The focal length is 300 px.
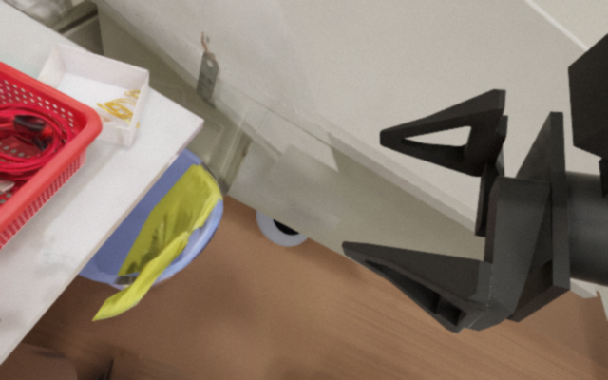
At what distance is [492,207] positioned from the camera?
0.514 feet

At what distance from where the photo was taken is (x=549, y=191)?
14.5 cm

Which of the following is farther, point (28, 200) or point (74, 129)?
point (74, 129)

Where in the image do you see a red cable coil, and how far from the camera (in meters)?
(46, 125), 0.254 meters

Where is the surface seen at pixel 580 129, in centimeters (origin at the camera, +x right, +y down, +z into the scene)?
(9.3, -2.0, 10.1)

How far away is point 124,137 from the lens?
33.0 cm

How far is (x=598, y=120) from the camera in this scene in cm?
9.5

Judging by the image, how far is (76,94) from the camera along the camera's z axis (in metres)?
0.347

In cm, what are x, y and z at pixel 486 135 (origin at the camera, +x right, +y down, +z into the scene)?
(11.8, -3.5, 19.4)

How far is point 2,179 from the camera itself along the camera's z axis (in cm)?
24.0

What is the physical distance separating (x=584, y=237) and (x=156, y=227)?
27.06 inches

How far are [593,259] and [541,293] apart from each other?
0.035 meters

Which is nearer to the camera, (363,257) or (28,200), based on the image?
(363,257)

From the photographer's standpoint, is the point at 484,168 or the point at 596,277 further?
the point at 484,168

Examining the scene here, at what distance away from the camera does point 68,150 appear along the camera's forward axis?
0.246 meters

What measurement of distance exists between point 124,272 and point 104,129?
39.2 cm

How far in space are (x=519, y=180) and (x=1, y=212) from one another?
324 mm

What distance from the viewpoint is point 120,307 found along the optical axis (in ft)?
1.702
